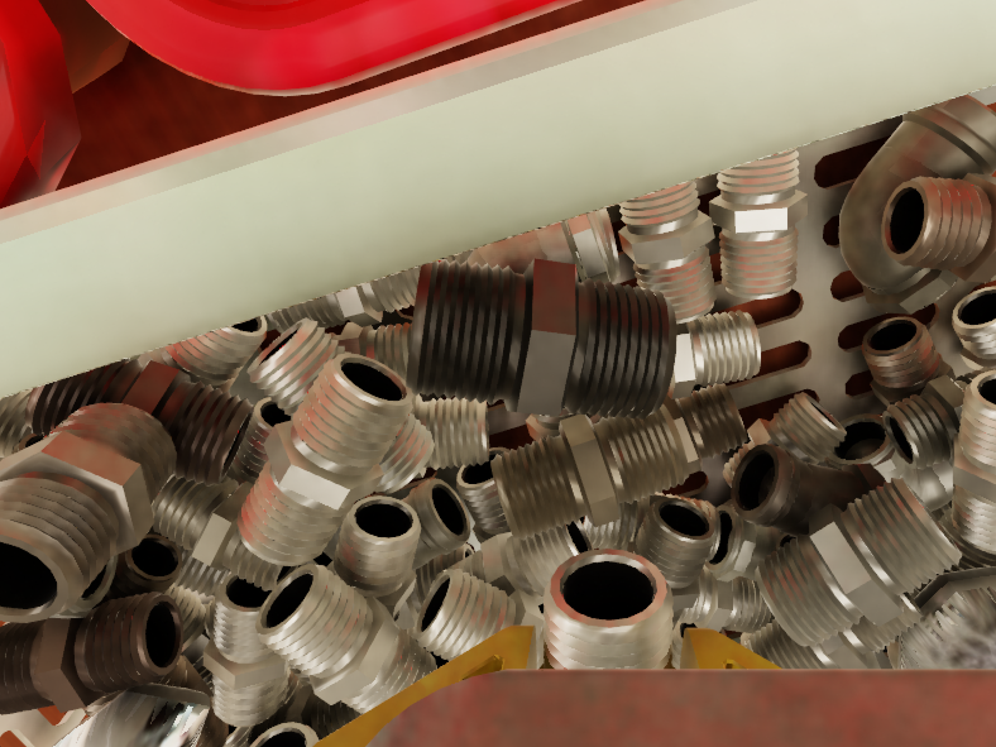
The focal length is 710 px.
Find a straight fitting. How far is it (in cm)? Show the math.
Pixel: (109, 470)
Edge pixels: (6, 457), (106, 563)
Size in the image = √((106 − 6)² + (563 − 457)²) = 146 px
Real size ≈ 2.7 cm
Depth = focal length × real size ÷ size in the image = 710 × 2.7 ÷ 146 = 13.1 cm
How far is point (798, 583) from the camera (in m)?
0.162
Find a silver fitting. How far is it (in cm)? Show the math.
Pixel: (756, 258)
Edge pixels: (719, 234), (801, 219)
Size in the image = √((801 − 719)² + (234 − 219)²) = 83 px
Real size ≈ 2.0 cm
Depth = focal length × real size ÷ size in the image = 710 × 2.0 ÷ 83 = 17.1 cm
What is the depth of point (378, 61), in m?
0.089
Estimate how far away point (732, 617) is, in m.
0.223
